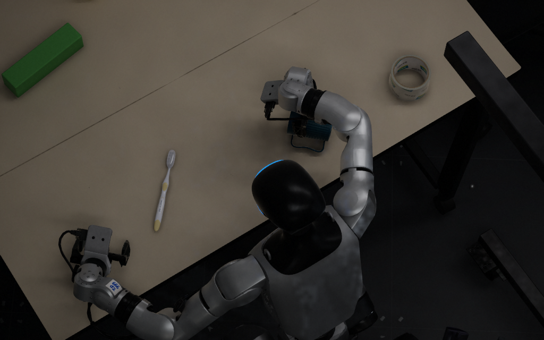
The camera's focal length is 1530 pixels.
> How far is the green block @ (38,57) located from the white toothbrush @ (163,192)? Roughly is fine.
42 centimetres.
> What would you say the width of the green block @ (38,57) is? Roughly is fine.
7 centimetres.
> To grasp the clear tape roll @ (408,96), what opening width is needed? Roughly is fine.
9 centimetres.
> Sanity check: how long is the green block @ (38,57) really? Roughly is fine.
20 centimetres.
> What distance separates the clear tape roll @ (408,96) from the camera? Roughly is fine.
339 centimetres.
